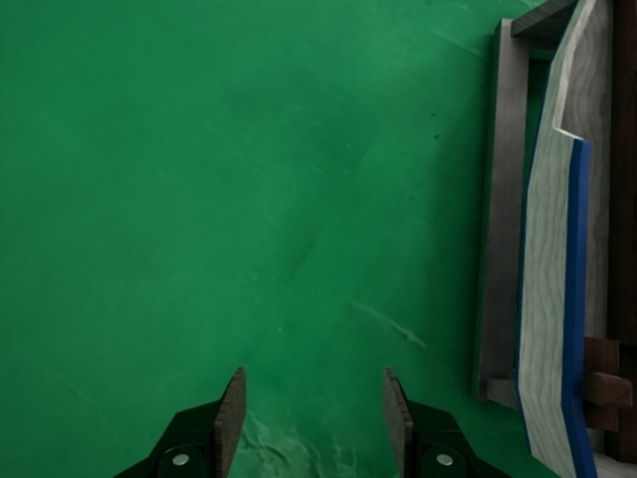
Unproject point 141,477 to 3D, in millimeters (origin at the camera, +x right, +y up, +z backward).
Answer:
(-42, -57, -101)

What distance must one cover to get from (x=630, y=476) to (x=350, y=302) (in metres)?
0.158

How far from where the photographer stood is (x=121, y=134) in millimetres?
296

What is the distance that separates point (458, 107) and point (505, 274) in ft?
0.393

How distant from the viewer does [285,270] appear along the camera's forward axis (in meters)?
0.280

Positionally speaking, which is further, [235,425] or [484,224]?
[484,224]

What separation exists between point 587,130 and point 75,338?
1.070 ft

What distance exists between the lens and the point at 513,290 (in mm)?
261

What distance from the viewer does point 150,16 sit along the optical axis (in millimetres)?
310

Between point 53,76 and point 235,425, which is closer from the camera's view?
point 235,425

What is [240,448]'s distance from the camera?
264mm

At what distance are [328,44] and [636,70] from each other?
18.6cm

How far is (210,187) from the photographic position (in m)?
0.289

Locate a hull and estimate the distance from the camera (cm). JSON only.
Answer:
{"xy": [565, 297], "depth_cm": 16.7}

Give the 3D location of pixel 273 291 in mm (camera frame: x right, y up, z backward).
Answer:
(-30, -34, -278)

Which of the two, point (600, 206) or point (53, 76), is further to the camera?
point (53, 76)

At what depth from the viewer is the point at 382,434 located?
0.863ft

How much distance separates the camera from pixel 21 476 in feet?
0.867
